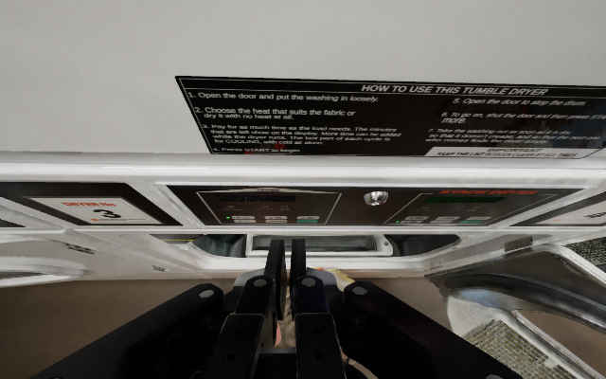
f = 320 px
Distance of the spot at [402, 254] from the lens in centimetres? Round it.
roughly 83cm

Depth to the spot at [320, 292], please. Answer in centimetres. Round it.
roughly 11cm

Range to the spot at [389, 141] in centimetres? Round it.
roughly 18cm

What distance is the spot at [494, 200] from the camera at in centimetres? Round it.
roughly 28cm

Calculate the distance from the spot at [3, 223] to the spot at [402, 254]. Answer in centimetres. Round it.
roughly 77cm

Camera distance of the spot at [3, 223] in centimetres? Round it.
roughly 34cm

How far from the camera would you say the spot at [100, 268] is in centimetres? Round it.
roughly 69cm

